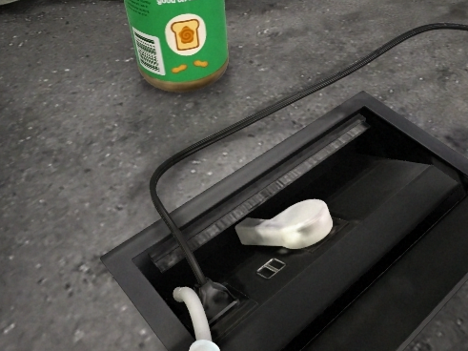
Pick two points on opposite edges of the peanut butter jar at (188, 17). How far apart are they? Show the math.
True size ≈ 7.0 cm
Edges: (128, 22), (225, 15)
Size in the image = √((225 − 128)² + (22 − 15)²) = 97 px
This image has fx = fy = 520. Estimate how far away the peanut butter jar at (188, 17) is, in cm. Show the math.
Distance from the camera = focal length × true size / size in the image = 520 × 7.0 / 97 = 37.5 cm
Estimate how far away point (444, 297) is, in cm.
21.3
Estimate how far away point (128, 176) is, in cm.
34.3
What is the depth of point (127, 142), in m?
0.366
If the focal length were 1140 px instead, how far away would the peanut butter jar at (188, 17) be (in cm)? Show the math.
Distance from the camera = focal length × true size / size in the image = 1140 × 7.0 / 97 = 82.3 cm
